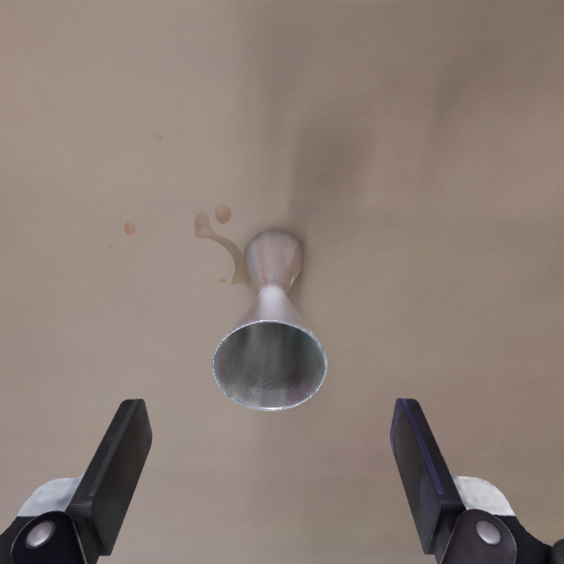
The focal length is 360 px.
How big is the sideways gap from the hand to point (21, 428), and which way? Reply in plain English. To be in line with point (21, 428), the fingertips should slide 23.5 centimetres left.
Is point (248, 61) on the left or right of the gripper as seen in the photo? Reply in plain English. Relative to the gripper, point (248, 61) is on the left.
How far must the arm move sideways so the gripper is aligned with point (454, 59)? Reply in plain English. The TCP must translate sideways to align with point (454, 59), by 10.0 centimetres right.
For this frame, decide whether the end effector is aligned with the silver metal jigger at (272, 356) to within 3 centimetres. (yes/no) yes
